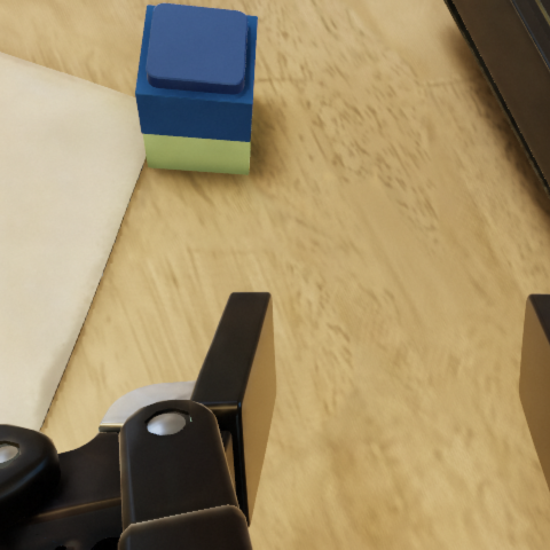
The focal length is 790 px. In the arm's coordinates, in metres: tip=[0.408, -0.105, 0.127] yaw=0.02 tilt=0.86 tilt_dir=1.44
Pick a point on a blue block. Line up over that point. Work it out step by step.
Blue block: pixel (185, 53)
Going straight down, the gripper lands at: (334, 443)
Gap right in the image ≈ -0.048 m
Gap up in the image ≈ 0.097 m
Image right, in the arm's axes = (cos(yaw), sin(yaw)) = (cos(0.02), sin(0.02)) = (1.000, 0.020)
Image up, in the arm's axes = (-sin(yaw), cos(yaw)) = (-0.020, 1.000)
Move = gap right · image right + gap up · image up = -0.048 · (1.000, 0.020) + 0.097 · (-0.020, 1.000) = (-0.050, 0.096) m
Goal = tip + move = (0.408, -0.105) + (-0.050, 0.096) = (0.358, -0.009) m
Distance to move = √((-0.050)² + 0.096²) = 0.108 m
Lined up before moving (within 0.02 m)? 0.108 ≥ 0.02, so no
